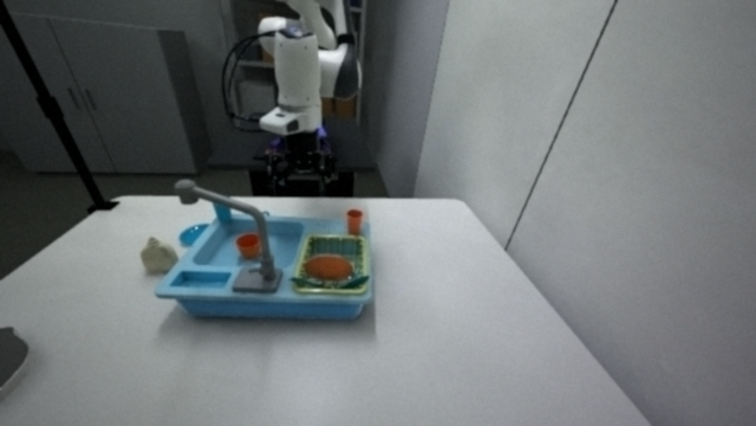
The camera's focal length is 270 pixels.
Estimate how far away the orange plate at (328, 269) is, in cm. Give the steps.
True size ≈ 9.5 cm
Opposite edges: (304, 268), (353, 268)
Size in pixels = 353 − 304 = 49 px
Distance from the camera = focal length × true size ÷ size in pixels = 270 × 9.5 ÷ 49 = 52.3 cm
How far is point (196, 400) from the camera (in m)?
0.419
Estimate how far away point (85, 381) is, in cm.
42.6
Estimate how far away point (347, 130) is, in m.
1.423
